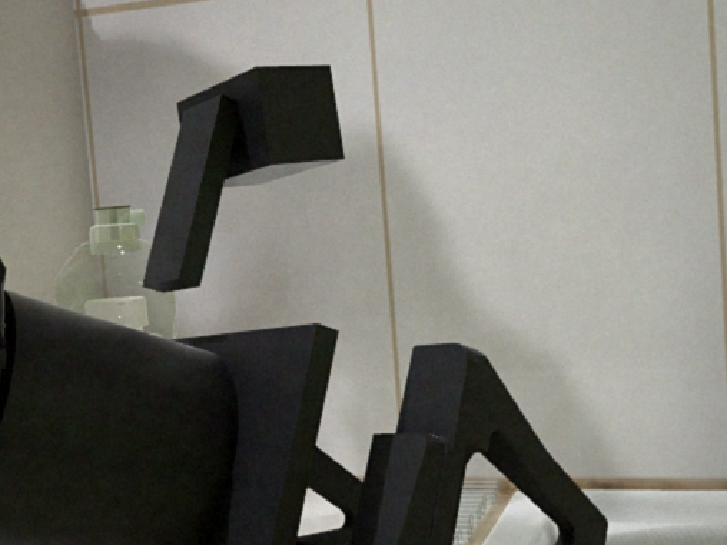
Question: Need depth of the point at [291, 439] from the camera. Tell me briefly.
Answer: It's about 0.248 m away.

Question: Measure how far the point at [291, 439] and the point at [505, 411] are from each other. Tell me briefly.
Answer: About 0.051 m, straight-line.

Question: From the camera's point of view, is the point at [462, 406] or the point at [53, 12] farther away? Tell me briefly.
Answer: The point at [53, 12] is further away.

